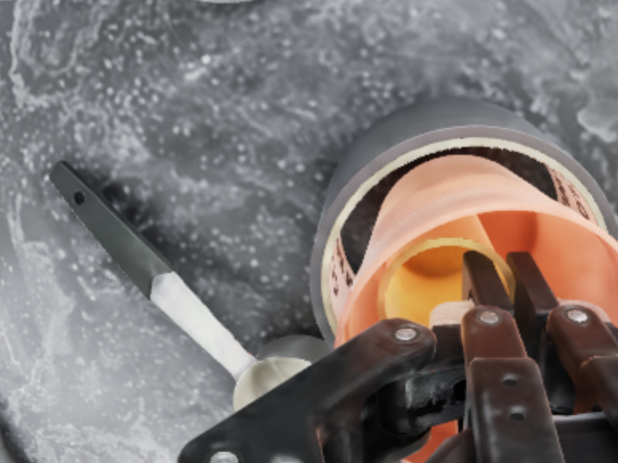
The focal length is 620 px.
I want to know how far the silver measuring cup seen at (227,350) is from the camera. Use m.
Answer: 0.211 m.
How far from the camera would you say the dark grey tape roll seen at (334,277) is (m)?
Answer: 0.183 m.
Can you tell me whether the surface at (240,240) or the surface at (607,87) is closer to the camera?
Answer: The surface at (607,87).
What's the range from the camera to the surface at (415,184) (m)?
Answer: 0.172 m.
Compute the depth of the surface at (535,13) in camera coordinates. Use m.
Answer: 0.180 m.
